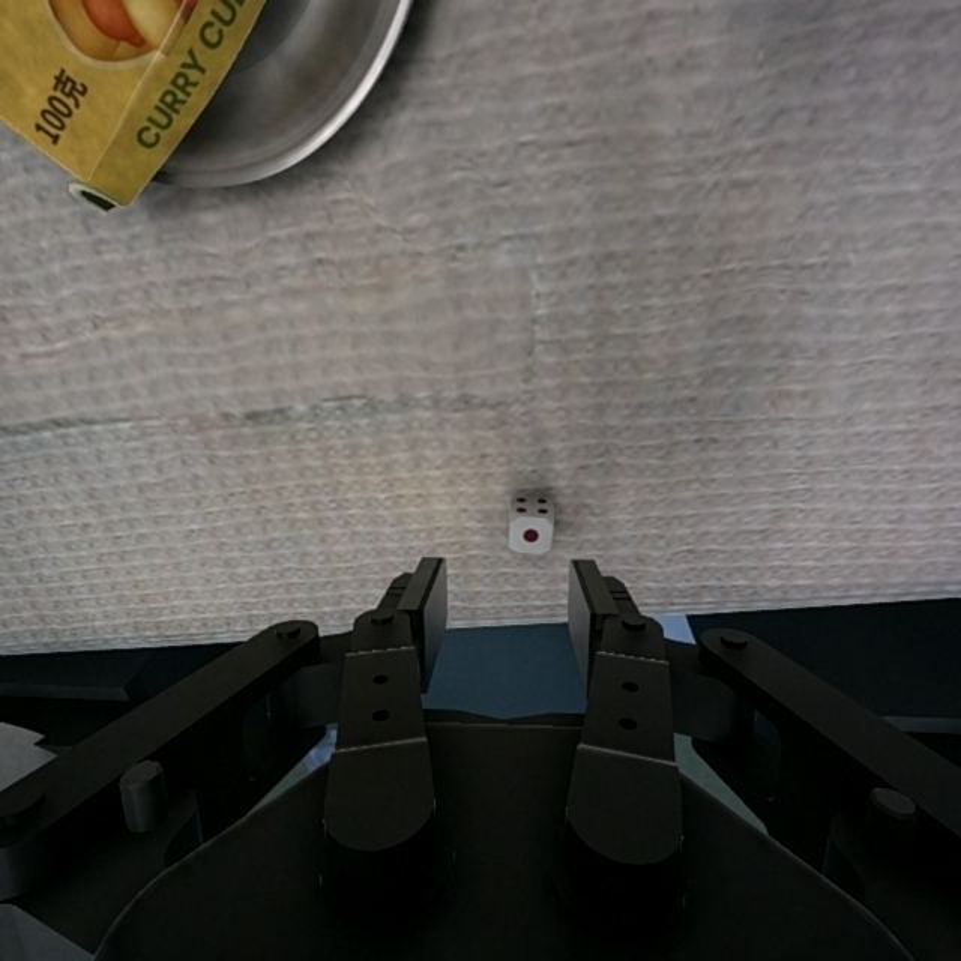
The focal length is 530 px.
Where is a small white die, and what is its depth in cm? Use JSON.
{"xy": [524, 536], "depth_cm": 19.1}
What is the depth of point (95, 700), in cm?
28.3
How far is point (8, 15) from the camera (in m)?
0.119
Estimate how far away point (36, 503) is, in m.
0.223
